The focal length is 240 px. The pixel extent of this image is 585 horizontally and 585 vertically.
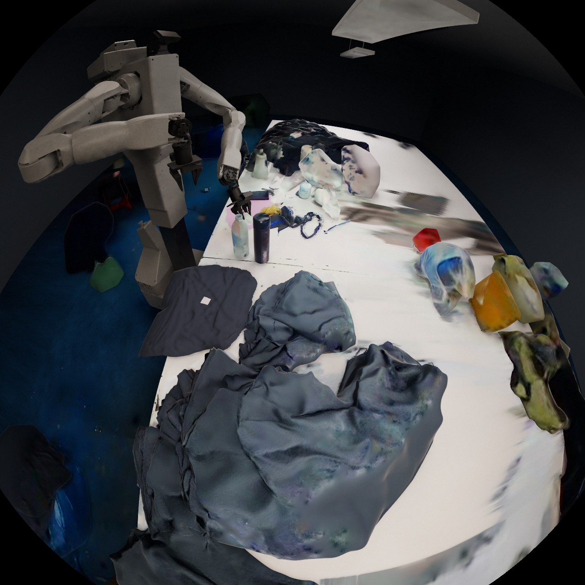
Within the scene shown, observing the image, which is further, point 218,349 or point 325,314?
point 325,314

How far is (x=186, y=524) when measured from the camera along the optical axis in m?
0.36

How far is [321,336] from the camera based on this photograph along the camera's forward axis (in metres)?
0.75

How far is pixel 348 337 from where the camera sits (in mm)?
783

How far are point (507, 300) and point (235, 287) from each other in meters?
1.20

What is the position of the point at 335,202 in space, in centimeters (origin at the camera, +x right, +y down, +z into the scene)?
(23.6, -49.0, 125.0)

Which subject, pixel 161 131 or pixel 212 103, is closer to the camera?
pixel 161 131

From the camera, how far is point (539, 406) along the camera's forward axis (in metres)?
0.58

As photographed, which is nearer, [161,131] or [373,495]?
[373,495]

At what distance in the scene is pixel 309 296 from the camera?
845 mm

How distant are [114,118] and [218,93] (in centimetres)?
54.1

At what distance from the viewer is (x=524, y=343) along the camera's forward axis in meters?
0.79

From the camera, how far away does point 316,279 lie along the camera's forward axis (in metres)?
0.89

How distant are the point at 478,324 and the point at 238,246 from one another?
45.96 inches

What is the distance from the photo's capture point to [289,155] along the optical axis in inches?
62.70

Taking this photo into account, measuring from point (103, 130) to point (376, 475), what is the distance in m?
1.03

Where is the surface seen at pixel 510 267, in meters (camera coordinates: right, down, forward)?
(1.236, -0.144, 0.978)

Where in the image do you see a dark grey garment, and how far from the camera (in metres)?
(208,311), 0.832 metres
